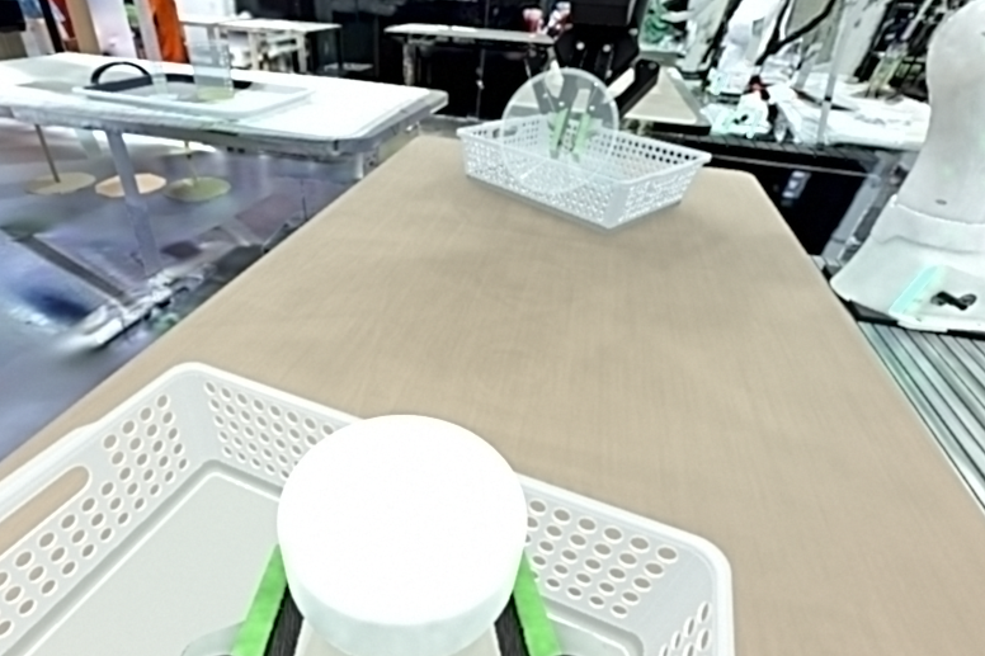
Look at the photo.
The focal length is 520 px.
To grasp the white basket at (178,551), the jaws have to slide left.
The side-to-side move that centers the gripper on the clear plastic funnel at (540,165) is 128 millimeters to the right.
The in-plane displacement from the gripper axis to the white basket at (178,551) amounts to 125 millimeters to the left and 80 millimeters down.
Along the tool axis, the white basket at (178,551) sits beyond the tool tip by 126 millimeters.
